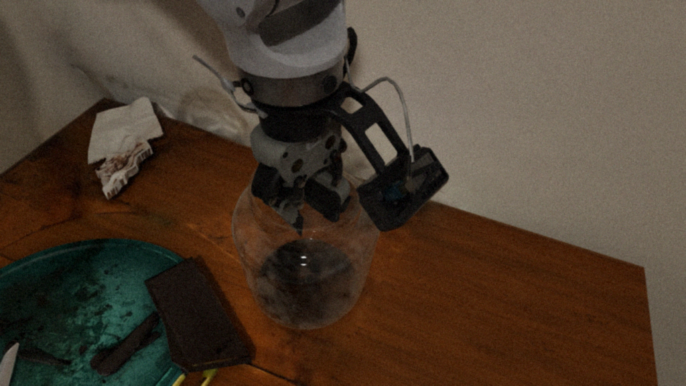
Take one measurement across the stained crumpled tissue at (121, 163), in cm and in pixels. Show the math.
True span ≈ 9.1 cm
Edge pixels: (102, 183), (146, 140)
Apparent span = √((146 − 102)² + (183 − 140)²) = 62 px
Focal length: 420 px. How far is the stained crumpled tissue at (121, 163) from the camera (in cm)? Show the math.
Distance = focal length × true span / apparent span = 420 × 9.1 / 62 = 61.6 cm
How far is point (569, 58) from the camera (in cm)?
43.7
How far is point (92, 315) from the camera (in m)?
0.462
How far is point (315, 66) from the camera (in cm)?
26.7
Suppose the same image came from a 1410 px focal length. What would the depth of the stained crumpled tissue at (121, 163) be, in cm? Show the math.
Distance = focal length × true span / apparent span = 1410 × 9.1 / 62 = 207.0 cm
